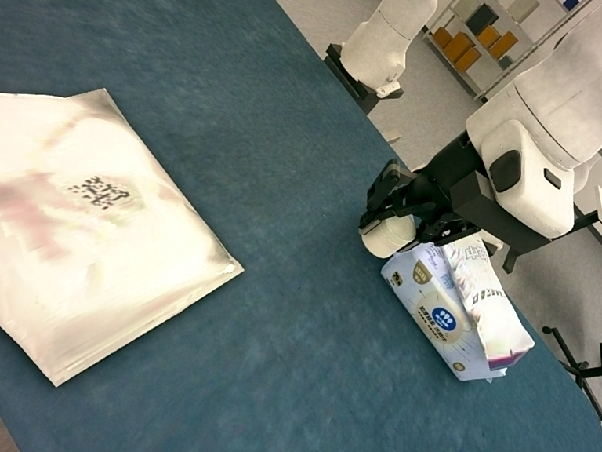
Straight-line distance, the small white packet seen at (506,345) to the point at (30,401)? Answer: 49.7 centimeters
Straight-line distance, the point at (414,20) to the white plastic bag seen at (81,191)? Answer: 71.3 centimeters
Straight-line distance, the point at (356,329) to the round white bottle seen at (381,250)? Answer: 12.6 centimeters
